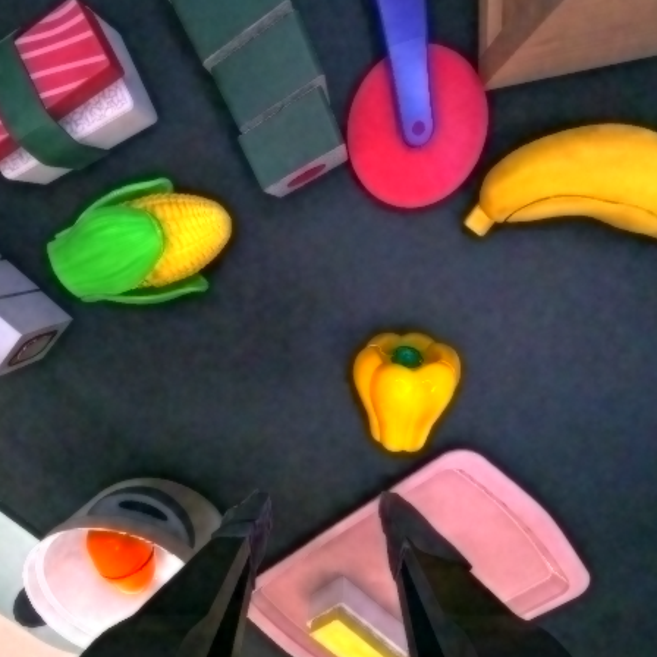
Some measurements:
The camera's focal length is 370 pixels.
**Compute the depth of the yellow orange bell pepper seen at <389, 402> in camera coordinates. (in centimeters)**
16.5 cm

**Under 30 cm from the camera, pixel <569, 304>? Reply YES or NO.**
YES

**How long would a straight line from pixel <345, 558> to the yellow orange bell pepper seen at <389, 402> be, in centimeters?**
15.3 cm

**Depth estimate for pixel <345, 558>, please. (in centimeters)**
24.3 cm

